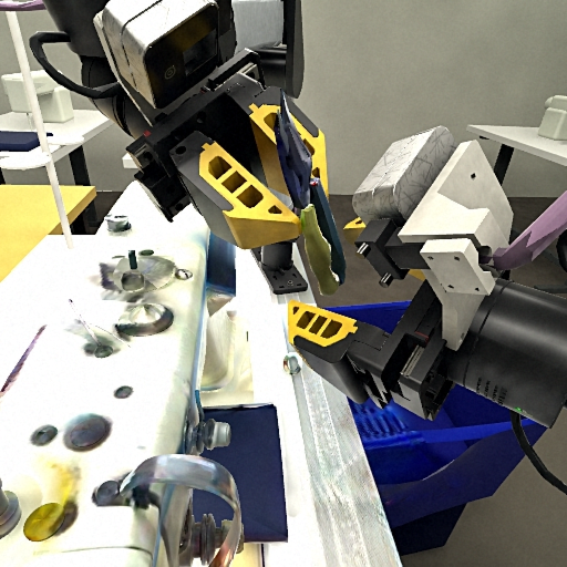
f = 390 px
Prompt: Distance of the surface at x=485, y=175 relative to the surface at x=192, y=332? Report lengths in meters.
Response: 0.189 metres.

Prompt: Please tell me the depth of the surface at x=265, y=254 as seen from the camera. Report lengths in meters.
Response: 0.773 metres.

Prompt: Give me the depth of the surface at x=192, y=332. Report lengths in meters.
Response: 0.255 metres.

